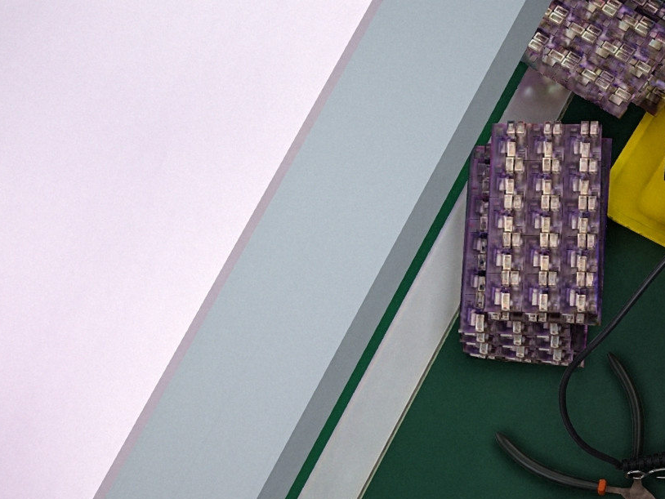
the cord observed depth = 5.2 feet.
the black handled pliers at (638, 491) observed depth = 5.6 feet.
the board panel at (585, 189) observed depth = 5.7 feet.
